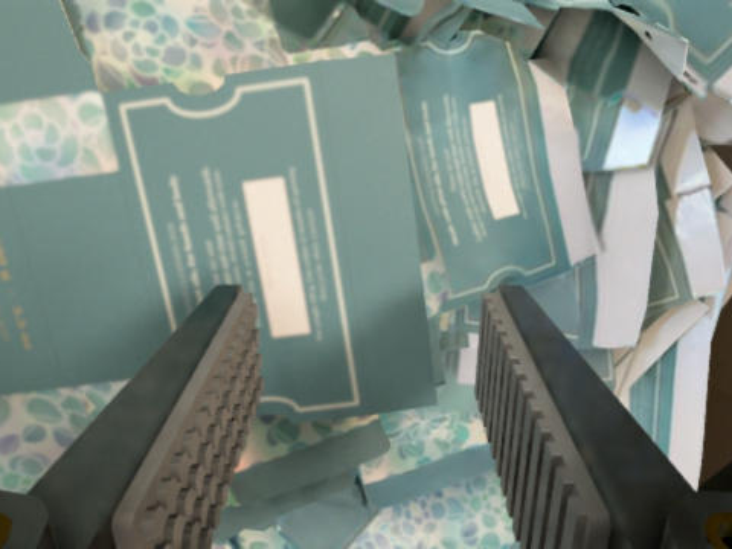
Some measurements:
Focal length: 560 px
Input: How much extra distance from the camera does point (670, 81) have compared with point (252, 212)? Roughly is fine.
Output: 4 cm
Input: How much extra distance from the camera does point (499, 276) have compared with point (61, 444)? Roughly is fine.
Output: 3 cm
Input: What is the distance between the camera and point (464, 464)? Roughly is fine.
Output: 18 cm
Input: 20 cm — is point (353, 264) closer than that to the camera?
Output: yes
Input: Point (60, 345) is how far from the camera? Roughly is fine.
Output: 13 cm
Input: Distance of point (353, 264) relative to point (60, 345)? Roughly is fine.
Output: 7 cm
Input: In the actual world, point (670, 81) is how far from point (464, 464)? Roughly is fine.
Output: 14 cm
